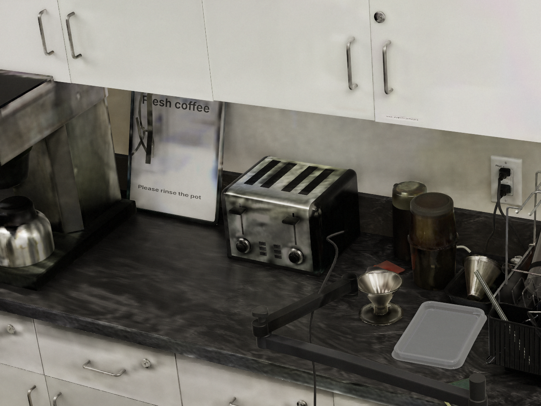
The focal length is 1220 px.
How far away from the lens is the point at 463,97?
2426 millimetres

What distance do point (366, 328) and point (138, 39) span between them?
2.710ft

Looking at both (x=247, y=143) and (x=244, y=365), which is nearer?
(x=244, y=365)

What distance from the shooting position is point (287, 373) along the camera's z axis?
2.59 m

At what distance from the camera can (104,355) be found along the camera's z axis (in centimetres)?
286.6

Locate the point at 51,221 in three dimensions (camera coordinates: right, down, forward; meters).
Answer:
(-0.563, 0.048, 3.136)

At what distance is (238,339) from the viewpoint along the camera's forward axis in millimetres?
2690

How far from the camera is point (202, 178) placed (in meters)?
3.18

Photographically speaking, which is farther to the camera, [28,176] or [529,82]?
[28,176]

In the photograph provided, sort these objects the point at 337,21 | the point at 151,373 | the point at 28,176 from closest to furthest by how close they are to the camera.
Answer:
the point at 337,21 < the point at 151,373 < the point at 28,176

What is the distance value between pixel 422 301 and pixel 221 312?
0.46 metres

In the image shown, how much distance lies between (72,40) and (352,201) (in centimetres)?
77.4

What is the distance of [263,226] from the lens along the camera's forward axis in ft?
9.56

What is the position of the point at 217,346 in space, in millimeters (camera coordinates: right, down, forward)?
(-117, 314, 2673)

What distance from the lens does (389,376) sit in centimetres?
194.0

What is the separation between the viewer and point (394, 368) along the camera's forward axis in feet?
6.39

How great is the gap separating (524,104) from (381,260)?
0.70 metres
